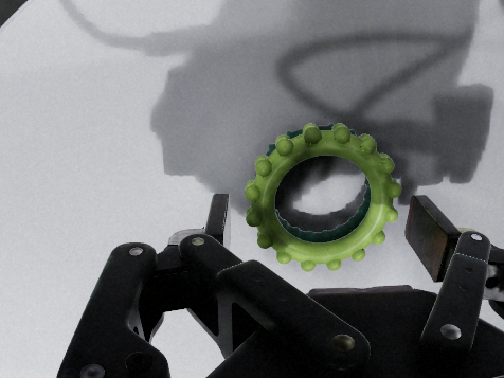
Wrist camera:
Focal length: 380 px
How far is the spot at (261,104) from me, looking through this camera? roughly 16.4 cm
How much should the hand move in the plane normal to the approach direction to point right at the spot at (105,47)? left by 9.6 cm, up by 6.8 cm
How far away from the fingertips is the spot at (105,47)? roughly 11.8 cm
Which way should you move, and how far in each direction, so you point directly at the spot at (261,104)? left by 2.6 cm, up by 4.0 cm
